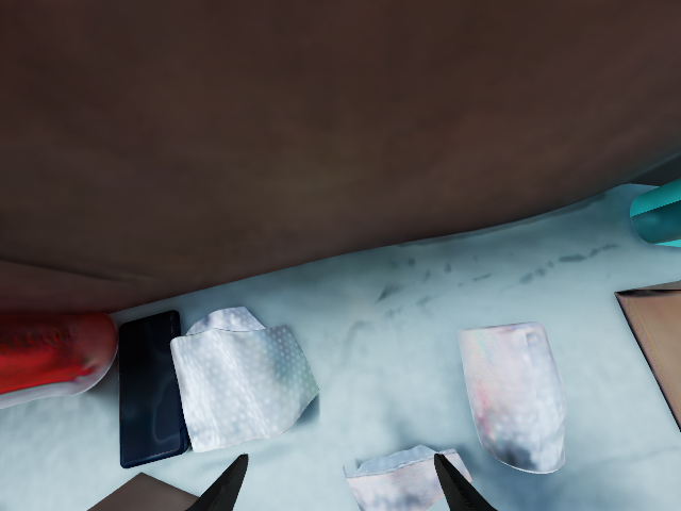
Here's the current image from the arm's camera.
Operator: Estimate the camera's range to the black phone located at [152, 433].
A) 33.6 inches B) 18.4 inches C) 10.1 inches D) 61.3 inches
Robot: C)
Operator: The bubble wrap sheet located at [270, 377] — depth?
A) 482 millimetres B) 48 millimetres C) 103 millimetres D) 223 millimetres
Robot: D)
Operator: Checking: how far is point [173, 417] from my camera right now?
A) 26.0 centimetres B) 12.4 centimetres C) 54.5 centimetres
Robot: A)
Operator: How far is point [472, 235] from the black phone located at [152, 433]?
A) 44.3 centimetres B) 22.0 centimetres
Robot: A)
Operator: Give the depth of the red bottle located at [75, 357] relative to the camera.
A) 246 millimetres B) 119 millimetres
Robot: A)
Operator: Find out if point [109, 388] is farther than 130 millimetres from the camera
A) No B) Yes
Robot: B)
